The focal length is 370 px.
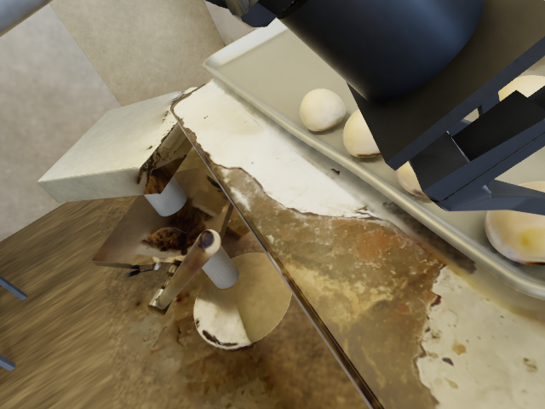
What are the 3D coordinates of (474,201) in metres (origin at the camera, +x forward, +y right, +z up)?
(0.150, 0.079, 0.001)

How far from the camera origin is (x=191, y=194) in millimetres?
1339

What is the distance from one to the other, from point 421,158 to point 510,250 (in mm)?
129

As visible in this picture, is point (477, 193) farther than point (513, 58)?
Yes

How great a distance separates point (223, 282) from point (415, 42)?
59.15 inches

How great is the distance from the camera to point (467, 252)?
224 millimetres

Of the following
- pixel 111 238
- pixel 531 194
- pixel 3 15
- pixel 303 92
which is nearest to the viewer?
pixel 3 15

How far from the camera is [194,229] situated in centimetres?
118.5

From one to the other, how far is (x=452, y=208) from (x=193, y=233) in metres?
1.077

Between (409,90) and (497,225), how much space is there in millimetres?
139

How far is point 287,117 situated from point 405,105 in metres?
0.336

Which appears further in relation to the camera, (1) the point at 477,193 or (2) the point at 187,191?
(2) the point at 187,191

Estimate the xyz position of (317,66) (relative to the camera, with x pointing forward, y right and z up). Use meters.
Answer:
(0.560, 0.066, 0.209)

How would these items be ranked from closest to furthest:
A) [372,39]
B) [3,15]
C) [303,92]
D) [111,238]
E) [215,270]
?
[3,15]
[372,39]
[303,92]
[111,238]
[215,270]

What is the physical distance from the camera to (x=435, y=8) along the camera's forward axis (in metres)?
0.127

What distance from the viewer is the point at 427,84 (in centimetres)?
14.1

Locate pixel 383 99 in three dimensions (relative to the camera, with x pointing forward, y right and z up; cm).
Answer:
(15.6, 4.6, 4.4)

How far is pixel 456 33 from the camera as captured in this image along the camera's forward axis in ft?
0.437

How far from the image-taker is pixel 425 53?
13.5 centimetres

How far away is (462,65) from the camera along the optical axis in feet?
0.431

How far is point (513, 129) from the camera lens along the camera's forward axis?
0.130 meters

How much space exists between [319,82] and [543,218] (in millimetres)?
358
